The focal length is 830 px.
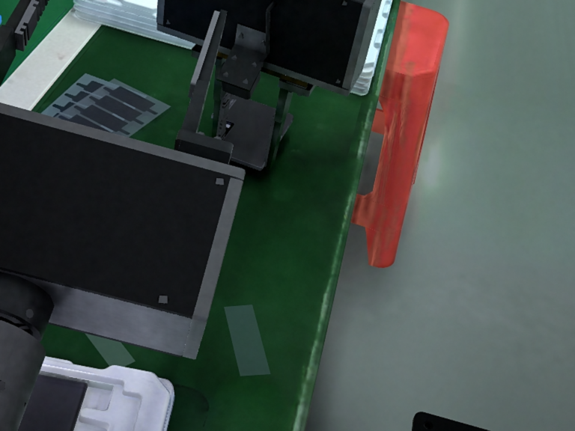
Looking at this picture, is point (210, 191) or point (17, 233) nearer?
point (17, 233)

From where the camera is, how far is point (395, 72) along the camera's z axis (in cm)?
151.9

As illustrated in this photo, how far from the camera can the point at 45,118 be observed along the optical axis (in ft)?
1.189

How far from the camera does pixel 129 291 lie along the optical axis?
32.7 cm

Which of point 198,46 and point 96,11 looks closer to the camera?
point 198,46

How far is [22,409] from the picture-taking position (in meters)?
0.313

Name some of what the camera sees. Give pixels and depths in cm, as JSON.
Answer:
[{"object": "stacked plastic trays", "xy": [159, 38], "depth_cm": 86.8}, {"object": "clear film strip", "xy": [254, 352], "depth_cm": 57.9}]

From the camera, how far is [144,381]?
1.739 ft

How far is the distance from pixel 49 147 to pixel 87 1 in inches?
21.49

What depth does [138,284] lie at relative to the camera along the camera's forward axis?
0.330m

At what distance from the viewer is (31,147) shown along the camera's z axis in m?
0.353

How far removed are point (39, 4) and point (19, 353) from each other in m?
0.195

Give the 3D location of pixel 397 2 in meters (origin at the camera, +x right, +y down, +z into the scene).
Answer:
(0.139, -0.268, 1.041)

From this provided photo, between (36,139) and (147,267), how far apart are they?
7.7 cm

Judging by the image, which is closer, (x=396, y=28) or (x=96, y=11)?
(x=96, y=11)

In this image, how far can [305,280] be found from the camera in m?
0.644

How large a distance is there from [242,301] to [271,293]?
2.5 centimetres

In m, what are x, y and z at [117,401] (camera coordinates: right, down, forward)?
(-0.107, 0.117, 0.521)
